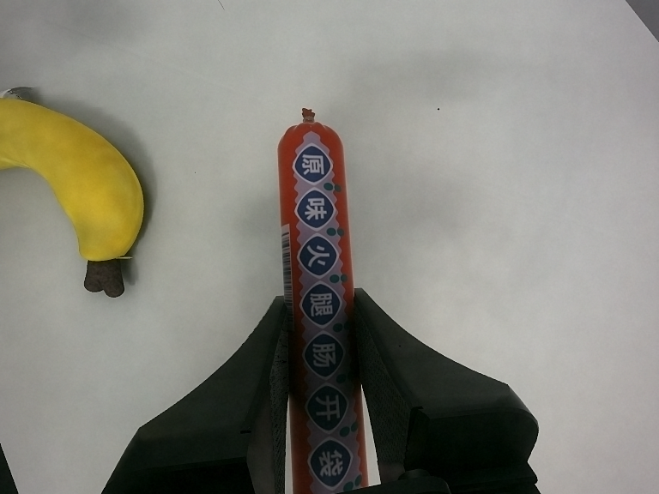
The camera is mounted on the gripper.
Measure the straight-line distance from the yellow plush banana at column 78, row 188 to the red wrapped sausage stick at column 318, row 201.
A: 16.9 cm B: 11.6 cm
A
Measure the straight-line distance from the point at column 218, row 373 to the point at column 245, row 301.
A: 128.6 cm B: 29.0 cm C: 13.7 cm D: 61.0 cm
C
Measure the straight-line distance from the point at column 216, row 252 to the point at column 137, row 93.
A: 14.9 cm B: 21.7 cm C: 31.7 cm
A
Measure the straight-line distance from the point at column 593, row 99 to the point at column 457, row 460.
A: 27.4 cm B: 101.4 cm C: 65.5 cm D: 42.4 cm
A
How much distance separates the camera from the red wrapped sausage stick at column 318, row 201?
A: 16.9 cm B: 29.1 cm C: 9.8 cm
C
